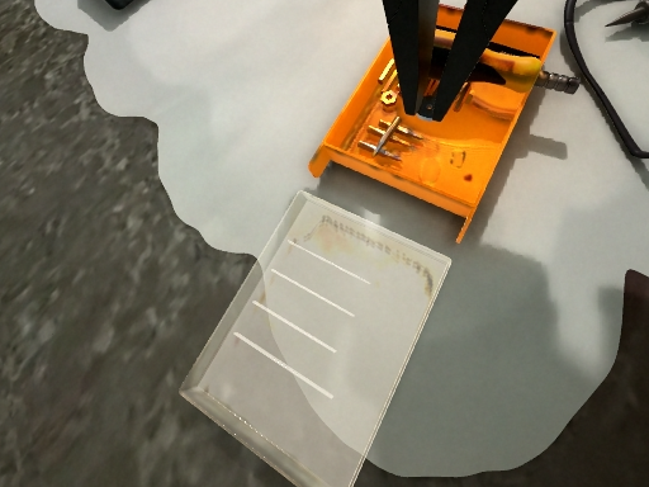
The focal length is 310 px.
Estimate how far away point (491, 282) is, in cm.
14.6
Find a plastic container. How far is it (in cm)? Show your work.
Location: (254, 377)
Opposite edges: (225, 310), (395, 388)
Span in the image = √((395 − 225)² + (388 − 310)²) = 187 px
Physical span ≈ 8.8 cm
Depth = focal length × physical span / span in the image = 310 × 8.8 / 187 = 14.6 cm
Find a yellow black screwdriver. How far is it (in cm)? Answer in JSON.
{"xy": [529, 75], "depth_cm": 14.8}
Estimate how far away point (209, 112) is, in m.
0.208
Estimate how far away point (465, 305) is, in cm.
14.5
